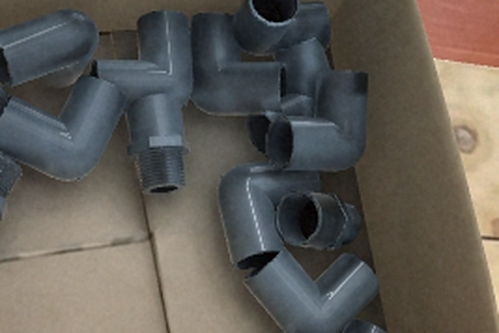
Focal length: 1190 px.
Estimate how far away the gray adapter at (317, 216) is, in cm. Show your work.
True size ~ 2.6 cm
Endpoints: (317, 193), (317, 248)
Apparent size = 248 - 193 = 55 px
Distance = focal length * true size / apparent size = 1190 * 2.6 / 55 = 56.3 cm
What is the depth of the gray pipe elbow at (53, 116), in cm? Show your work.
True size ~ 4.7 cm
Endpoints: (11, 96), (107, 143)
Apparent size = sqrt((107 - 11)**2 + (143 - 96)**2) = 107 px
Distance = focal length * true size / apparent size = 1190 * 4.7 / 107 = 52.3 cm
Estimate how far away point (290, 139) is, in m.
0.569
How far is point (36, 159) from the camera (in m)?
0.528
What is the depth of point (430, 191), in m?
0.531
